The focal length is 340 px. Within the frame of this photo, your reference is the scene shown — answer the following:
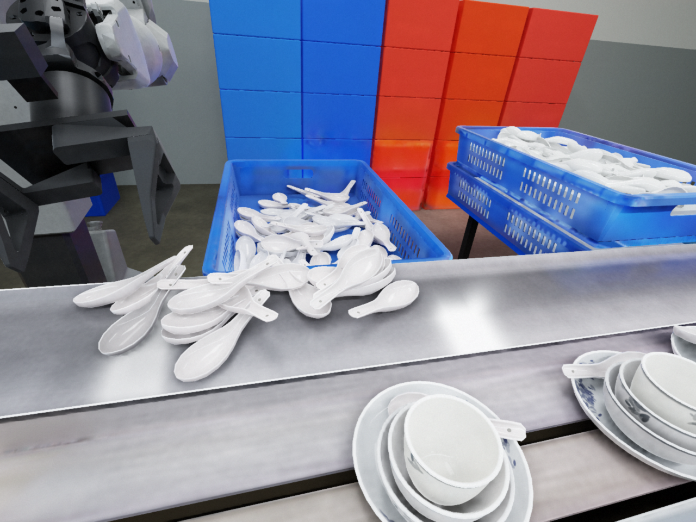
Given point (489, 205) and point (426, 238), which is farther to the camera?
point (489, 205)

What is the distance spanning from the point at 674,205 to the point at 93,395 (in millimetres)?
908

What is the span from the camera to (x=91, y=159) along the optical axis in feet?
0.90

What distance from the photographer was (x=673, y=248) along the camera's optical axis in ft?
2.11

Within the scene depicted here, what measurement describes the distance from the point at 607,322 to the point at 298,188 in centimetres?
80.1

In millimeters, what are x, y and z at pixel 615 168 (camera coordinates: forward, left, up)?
(754, -585, 202)

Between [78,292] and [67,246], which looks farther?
[67,246]

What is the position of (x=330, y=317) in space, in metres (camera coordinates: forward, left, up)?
(0.428, 0.021, -0.071)

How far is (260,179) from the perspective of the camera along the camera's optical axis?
39.40 inches

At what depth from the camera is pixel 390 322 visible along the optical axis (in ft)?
1.42

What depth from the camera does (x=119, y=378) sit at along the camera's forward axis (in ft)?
1.11

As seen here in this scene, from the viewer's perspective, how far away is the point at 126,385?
1.090 feet

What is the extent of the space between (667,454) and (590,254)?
1.205ft

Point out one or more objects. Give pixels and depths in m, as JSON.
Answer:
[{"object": "spoon", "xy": [109, 290], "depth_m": 0.420}, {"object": "blue crate", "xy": [499, 221], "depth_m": 0.886}]

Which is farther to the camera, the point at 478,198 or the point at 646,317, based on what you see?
the point at 478,198

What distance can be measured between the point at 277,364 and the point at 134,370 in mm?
141

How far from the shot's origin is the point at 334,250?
2.462 feet

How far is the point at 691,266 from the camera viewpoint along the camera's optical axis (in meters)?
0.61
